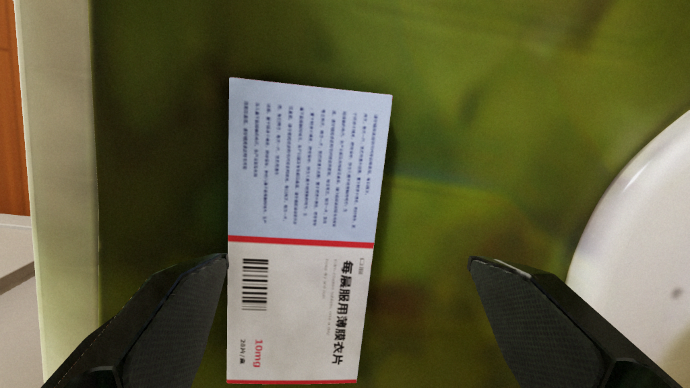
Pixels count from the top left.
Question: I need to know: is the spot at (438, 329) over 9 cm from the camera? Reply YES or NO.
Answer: YES

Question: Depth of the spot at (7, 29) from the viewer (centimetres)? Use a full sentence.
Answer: The estimated depth of the spot at (7, 29) from the camera is 74.4 cm.

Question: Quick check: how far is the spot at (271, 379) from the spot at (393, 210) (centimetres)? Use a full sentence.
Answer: The distance from the spot at (271, 379) to the spot at (393, 210) is 9.9 cm.

